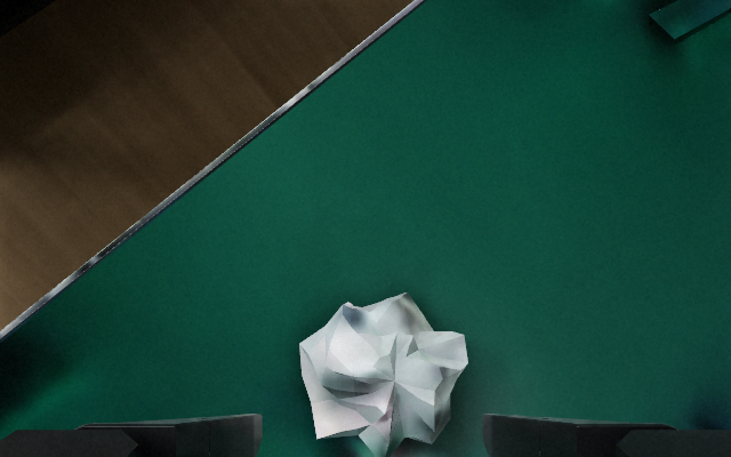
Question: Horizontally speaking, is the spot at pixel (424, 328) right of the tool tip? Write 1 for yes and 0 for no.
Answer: 1

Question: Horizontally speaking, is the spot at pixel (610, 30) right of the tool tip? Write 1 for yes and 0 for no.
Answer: 1

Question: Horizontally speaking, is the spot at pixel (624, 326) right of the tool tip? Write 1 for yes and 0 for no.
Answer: 1

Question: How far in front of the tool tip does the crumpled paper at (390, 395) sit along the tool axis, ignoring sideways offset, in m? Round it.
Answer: 0.04 meters in the pointing direction.

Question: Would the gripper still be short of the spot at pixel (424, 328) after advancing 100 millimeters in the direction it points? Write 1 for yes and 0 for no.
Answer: 0

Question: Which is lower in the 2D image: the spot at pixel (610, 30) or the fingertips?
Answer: The fingertips are lower in the 2D image.

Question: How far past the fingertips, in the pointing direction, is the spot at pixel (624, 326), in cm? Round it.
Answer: About 13 centimeters, forward only.

